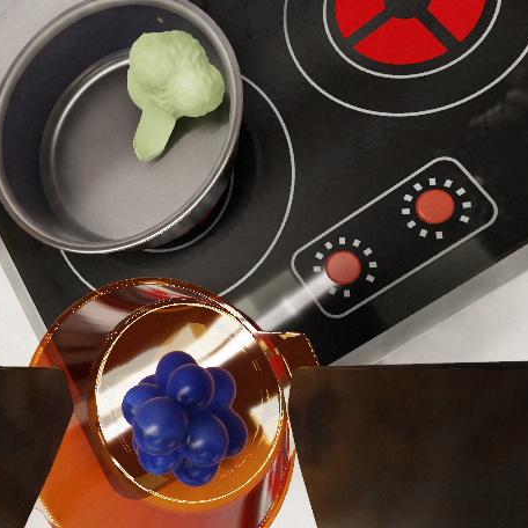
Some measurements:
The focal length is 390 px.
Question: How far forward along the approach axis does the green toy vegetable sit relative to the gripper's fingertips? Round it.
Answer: 0.09 meters.

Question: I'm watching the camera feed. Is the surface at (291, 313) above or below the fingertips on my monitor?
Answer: Above.

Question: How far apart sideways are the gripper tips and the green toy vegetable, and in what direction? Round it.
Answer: 0.01 meters left.

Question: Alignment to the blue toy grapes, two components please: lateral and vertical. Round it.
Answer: 0.00 meters right / 0.04 meters down.

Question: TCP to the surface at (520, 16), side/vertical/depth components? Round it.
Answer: 0.11 meters right / 0.07 meters up / 0.10 meters forward.

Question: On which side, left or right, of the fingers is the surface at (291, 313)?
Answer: Right.

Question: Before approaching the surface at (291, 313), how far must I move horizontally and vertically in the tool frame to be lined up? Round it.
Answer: 0.04 meters right / 0.02 meters down.

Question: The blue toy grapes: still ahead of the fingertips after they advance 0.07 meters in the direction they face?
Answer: No.

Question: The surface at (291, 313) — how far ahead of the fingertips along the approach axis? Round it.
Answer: 0.06 meters.

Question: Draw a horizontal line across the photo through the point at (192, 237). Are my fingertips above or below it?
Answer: Below.

